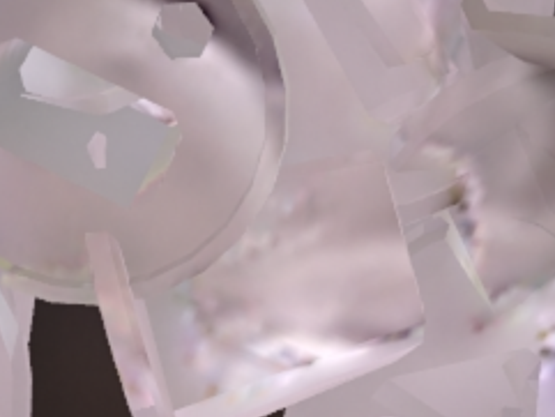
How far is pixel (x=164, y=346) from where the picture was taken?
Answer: 469 mm
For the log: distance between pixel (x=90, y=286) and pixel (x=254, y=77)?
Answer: 22 mm
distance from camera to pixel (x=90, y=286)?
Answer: 464 mm
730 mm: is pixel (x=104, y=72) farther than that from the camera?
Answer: no
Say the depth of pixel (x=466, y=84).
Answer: 474 mm
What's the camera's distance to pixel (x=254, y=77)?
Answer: 458 mm
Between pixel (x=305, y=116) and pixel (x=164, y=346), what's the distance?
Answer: 23 mm
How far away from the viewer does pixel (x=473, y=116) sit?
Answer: 475 mm
